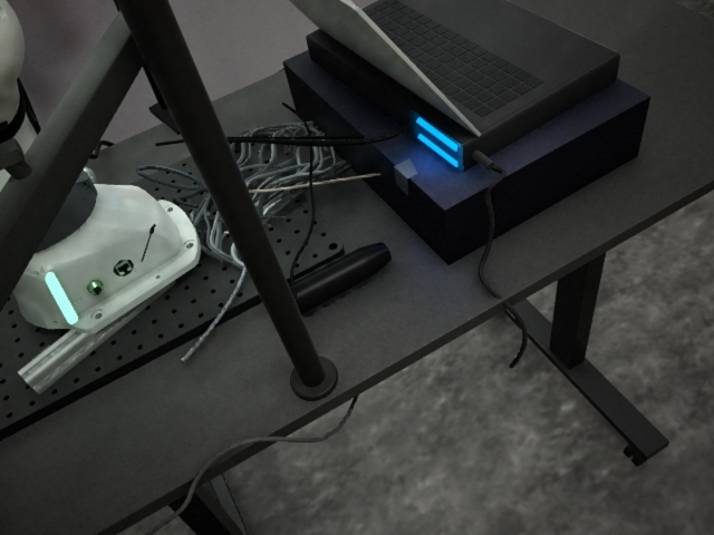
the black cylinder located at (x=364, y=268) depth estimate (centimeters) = 74.3
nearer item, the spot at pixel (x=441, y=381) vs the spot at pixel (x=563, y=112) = spot at pixel (x=563, y=112)
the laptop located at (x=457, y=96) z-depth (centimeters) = 75.3
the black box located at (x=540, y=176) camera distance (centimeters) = 75.0
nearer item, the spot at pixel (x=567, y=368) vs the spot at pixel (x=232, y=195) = spot at pixel (x=232, y=195)
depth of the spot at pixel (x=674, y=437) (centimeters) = 157.9
